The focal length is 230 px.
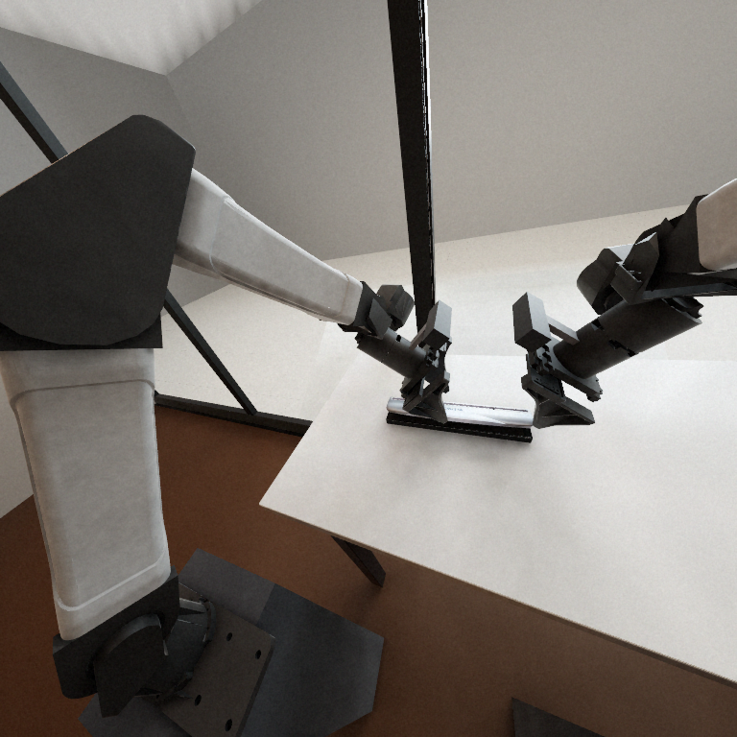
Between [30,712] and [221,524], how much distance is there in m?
0.678

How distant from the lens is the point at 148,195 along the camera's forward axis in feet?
0.395

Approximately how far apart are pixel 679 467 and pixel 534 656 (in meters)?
0.781

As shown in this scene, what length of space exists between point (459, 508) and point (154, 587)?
33.7 cm

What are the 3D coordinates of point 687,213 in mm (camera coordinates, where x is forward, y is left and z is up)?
(174, -243, 118)

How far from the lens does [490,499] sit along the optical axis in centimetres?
33.1

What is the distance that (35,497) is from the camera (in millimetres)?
137

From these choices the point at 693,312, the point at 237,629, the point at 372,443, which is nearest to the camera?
the point at 693,312

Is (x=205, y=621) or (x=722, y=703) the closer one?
(x=205, y=621)

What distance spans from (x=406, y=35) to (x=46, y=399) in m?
0.681

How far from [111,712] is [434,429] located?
43.9 cm

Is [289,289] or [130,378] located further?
[289,289]

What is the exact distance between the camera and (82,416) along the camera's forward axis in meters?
0.134

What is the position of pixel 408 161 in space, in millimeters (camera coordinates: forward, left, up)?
(486, -85, 441)

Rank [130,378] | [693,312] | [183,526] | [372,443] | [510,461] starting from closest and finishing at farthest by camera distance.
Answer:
[130,378], [693,312], [510,461], [372,443], [183,526]

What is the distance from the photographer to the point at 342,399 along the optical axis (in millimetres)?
564

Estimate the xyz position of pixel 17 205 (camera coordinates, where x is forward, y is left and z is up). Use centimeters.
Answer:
(9.4, 14.4, 6.7)

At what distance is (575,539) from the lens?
0.915 feet

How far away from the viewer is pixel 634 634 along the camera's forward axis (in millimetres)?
218

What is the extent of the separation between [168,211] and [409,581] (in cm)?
115.7

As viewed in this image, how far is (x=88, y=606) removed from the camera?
0.501ft

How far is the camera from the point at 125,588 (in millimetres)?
166
